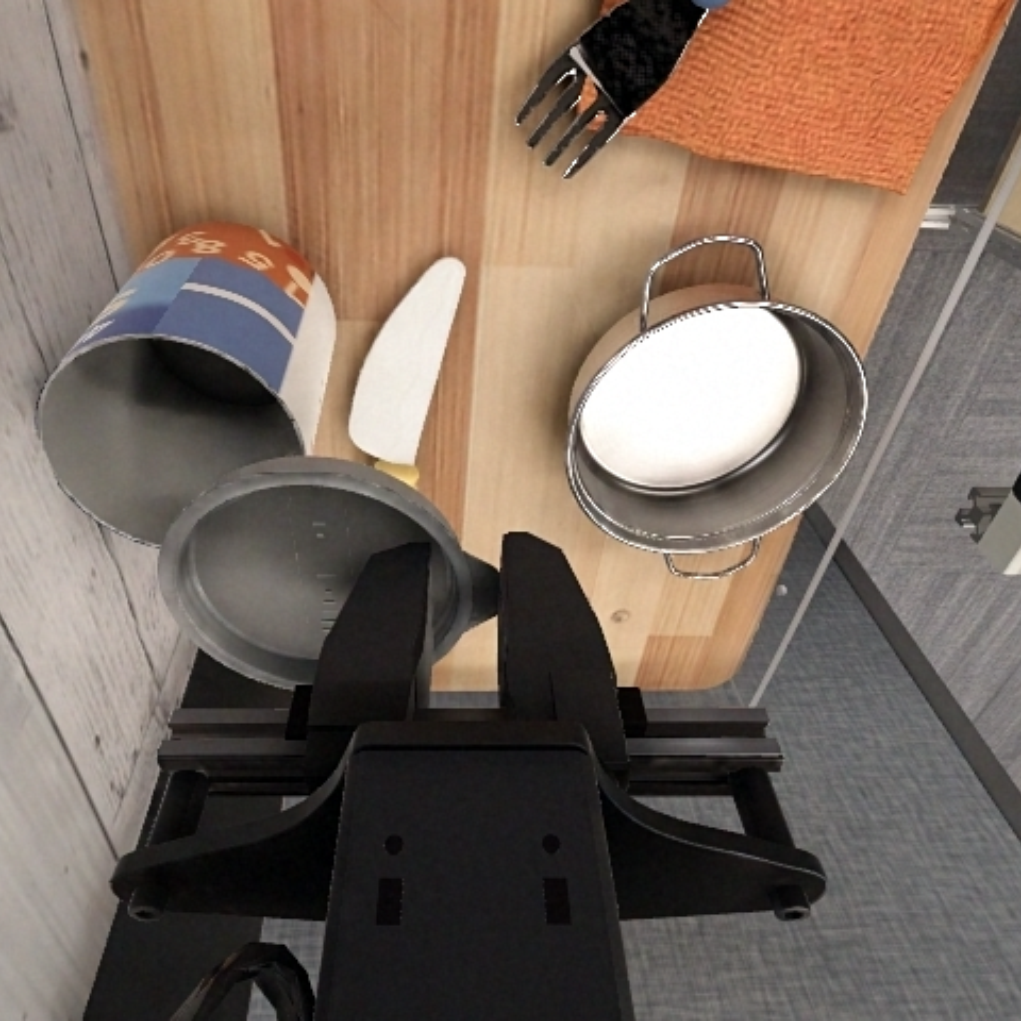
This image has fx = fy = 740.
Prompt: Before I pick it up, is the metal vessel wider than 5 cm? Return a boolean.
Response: true

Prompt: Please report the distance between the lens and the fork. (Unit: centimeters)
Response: Somewhere near 18.8 cm.

